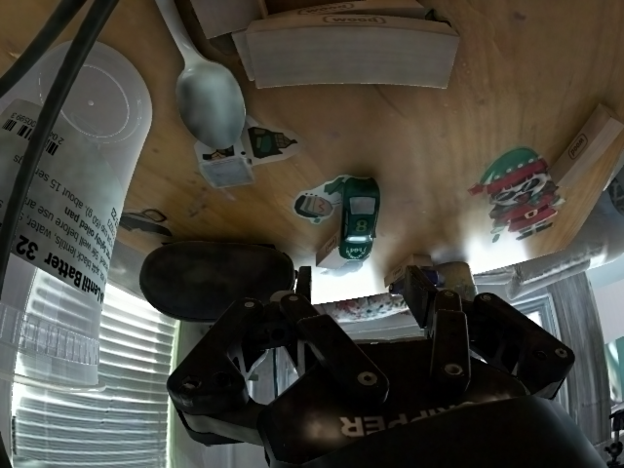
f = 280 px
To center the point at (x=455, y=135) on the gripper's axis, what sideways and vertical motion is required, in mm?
60 mm to the right and 89 mm up
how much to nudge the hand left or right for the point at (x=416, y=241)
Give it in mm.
76 mm to the right
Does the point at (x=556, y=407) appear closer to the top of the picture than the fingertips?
no
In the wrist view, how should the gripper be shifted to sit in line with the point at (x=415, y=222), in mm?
64 mm to the right and 16 mm up
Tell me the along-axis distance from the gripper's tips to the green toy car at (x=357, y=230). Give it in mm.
~34 mm
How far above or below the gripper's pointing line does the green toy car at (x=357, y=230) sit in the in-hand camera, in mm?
21 mm up
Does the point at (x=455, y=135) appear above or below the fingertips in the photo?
above
